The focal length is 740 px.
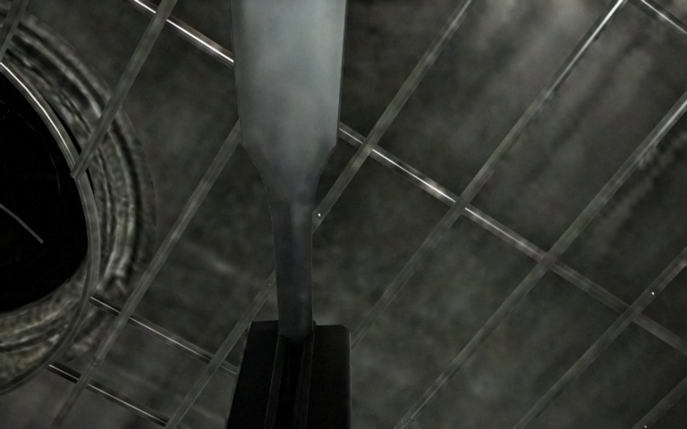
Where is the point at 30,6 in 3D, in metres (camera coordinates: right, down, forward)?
(-0.080, -0.053, 0.188)

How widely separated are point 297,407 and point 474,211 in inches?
3.74

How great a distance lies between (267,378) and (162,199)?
0.386ft

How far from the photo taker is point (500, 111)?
0.20m

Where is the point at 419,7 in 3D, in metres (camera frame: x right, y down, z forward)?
(0.019, -0.052, 0.185)

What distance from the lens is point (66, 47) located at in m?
0.19

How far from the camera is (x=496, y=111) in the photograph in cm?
19.6

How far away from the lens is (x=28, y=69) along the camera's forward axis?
197 millimetres

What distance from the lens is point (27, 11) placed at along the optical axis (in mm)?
189

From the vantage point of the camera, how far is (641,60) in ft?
0.62

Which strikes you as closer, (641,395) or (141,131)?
(141,131)

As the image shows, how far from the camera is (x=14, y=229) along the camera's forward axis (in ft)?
0.76

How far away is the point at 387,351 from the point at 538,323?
46mm

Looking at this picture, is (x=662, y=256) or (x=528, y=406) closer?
(x=662, y=256)

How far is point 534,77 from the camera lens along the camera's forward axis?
0.19m

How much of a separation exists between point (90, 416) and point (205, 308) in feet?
0.19

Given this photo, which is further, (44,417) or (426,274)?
(44,417)

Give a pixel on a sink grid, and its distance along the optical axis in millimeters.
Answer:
(600, 345), 191 millimeters
